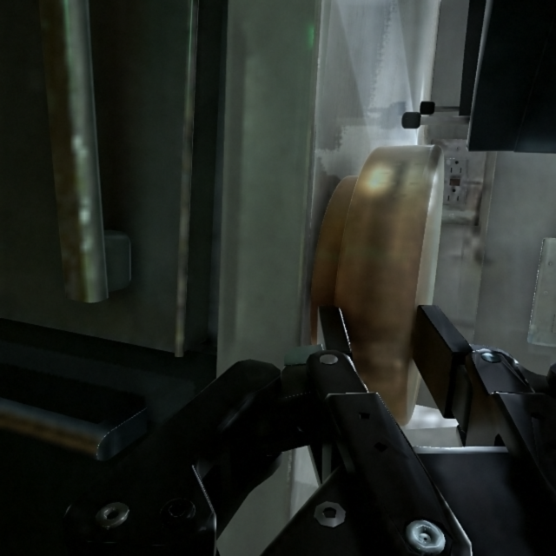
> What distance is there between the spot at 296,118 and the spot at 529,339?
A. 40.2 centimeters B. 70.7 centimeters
B. 70.7 centimeters
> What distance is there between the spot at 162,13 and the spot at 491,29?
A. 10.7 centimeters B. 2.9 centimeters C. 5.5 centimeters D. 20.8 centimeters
D. 20.8 centimeters
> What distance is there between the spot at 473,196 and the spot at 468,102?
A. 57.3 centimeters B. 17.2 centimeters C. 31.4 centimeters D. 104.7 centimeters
C. 31.4 centimeters
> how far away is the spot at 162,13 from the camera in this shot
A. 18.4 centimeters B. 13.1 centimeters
A. 18.4 centimeters
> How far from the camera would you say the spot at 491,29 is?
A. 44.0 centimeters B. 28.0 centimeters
B. 28.0 centimeters
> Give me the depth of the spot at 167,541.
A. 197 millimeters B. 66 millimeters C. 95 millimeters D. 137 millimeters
B. 66 millimeters
